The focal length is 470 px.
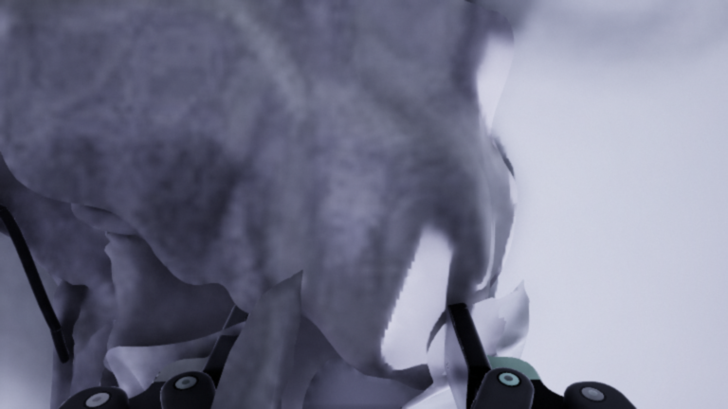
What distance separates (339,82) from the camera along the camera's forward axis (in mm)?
145

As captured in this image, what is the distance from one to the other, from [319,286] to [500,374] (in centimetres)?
5.4

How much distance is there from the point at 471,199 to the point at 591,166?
9.4 cm

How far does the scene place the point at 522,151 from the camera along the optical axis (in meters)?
0.209

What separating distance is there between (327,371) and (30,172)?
6.74 inches

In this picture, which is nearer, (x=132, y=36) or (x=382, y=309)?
(x=132, y=36)

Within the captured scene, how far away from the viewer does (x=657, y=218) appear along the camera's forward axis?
21.9cm

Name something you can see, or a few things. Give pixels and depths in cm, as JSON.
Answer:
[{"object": "black cable", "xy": [8, 219], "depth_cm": 16.9}]

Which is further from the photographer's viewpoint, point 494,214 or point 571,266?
point 571,266

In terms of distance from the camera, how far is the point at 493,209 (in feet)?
0.636

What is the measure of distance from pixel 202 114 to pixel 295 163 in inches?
1.13

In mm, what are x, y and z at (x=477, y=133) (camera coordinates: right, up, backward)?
(46, 29, -193)

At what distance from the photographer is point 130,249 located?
0.513 feet

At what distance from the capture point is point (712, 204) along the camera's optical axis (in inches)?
8.53

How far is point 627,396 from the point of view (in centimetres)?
24.9

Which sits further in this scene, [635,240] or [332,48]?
[635,240]

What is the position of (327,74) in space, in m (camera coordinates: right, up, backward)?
(-0.011, 0.040, -0.145)

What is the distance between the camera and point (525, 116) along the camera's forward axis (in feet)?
0.669
